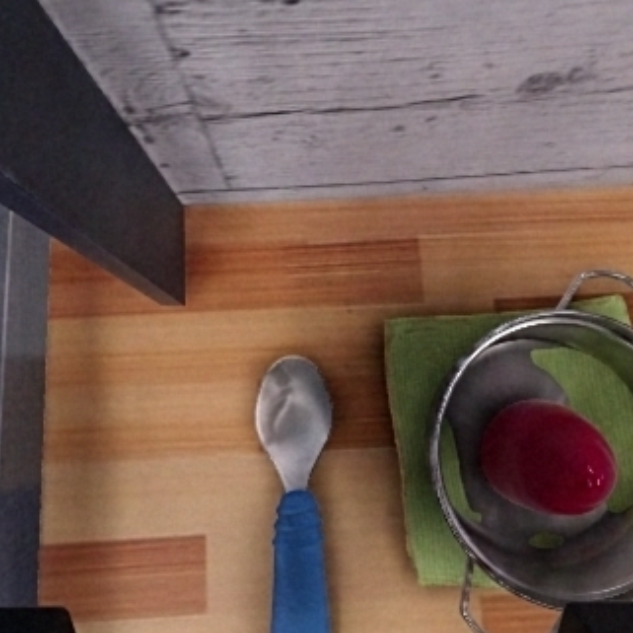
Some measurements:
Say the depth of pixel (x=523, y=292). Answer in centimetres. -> The depth is 20 centimetres.
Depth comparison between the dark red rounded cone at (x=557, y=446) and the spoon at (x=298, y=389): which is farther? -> That's the spoon.
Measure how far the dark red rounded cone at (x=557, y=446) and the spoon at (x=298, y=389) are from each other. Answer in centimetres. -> Around 10 centimetres, point to point.
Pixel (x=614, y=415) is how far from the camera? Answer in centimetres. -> Looks like 18 centimetres.
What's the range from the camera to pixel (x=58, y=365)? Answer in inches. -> 8 inches or so.
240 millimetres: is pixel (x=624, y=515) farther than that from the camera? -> No
